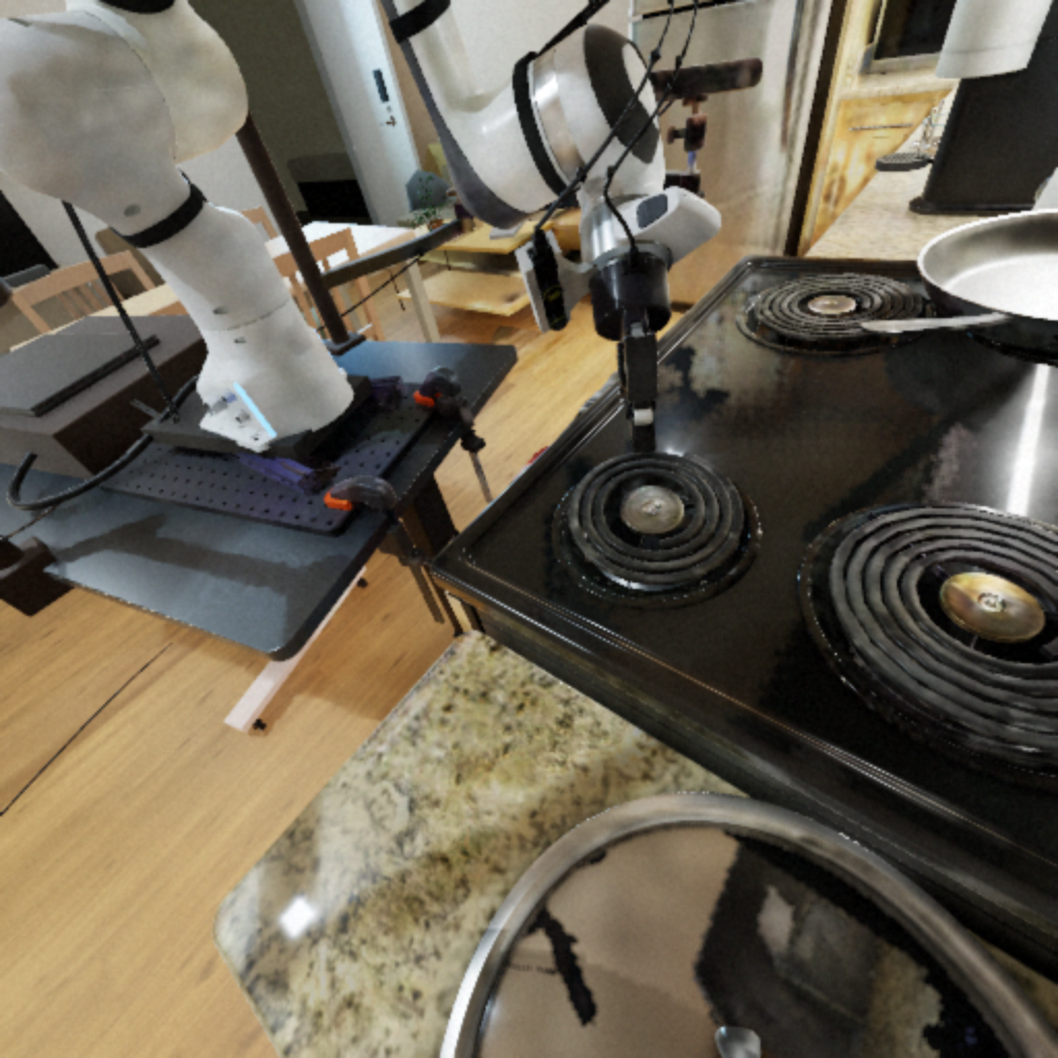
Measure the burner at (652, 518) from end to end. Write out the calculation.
True size ≈ 14.6 cm
Opposite edges: (572, 532), (741, 503)
Size in the image = √((741 − 572)² + (532 − 503)²) = 171 px
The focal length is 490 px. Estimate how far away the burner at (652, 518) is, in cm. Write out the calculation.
Depth = focal length × true size ÷ size in the image = 490 × 14.6 ÷ 171 = 41.8 cm
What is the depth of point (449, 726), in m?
0.402
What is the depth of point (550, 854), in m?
0.316
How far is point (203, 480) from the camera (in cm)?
68.3
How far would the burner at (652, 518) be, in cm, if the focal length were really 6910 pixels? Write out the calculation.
Depth = focal length × true size ÷ size in the image = 6910 × 14.6 ÷ 171 = 590.0 cm
